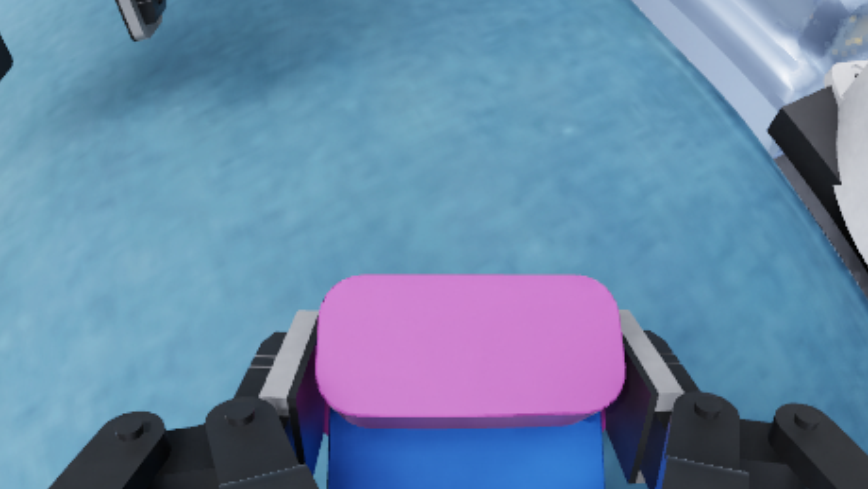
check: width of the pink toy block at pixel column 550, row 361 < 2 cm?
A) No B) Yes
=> A
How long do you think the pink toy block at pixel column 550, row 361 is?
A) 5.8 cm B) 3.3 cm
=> A
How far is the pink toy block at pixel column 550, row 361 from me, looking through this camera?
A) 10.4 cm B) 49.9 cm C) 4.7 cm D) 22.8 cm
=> A
